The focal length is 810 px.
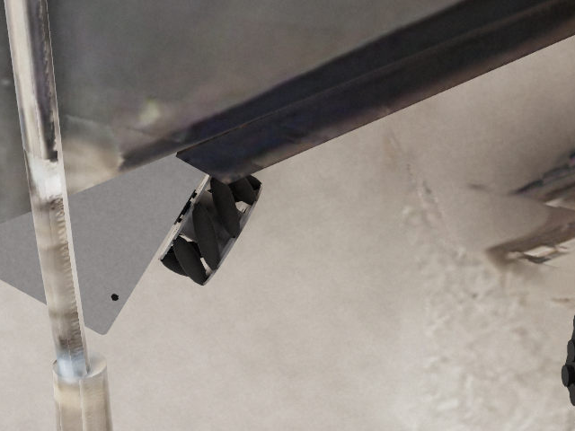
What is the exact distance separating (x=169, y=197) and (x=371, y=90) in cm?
70.2

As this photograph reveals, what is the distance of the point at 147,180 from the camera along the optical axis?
948 millimetres

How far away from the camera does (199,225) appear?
1111 millimetres

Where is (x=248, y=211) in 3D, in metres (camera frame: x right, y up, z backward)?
(-0.055, 0.006, -1.146)

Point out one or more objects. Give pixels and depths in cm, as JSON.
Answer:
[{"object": "long metal rod", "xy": [39, 128], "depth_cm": 25.1}]

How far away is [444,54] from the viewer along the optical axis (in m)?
0.27

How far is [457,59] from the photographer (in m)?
0.27

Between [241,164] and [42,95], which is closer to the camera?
[42,95]

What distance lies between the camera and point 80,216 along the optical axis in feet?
3.19

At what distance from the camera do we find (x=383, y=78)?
27.1 cm

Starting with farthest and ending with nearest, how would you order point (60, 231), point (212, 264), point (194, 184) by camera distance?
point (212, 264) → point (194, 184) → point (60, 231)

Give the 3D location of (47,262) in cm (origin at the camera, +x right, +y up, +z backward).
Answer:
(-8.1, -1.6, -27.2)

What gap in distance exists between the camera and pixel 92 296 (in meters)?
1.02

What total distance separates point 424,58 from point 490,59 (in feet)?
0.07

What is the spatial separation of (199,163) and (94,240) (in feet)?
2.38

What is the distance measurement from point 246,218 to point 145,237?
191 millimetres

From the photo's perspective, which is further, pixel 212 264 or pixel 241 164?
pixel 212 264

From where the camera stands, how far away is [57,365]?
0.30 meters
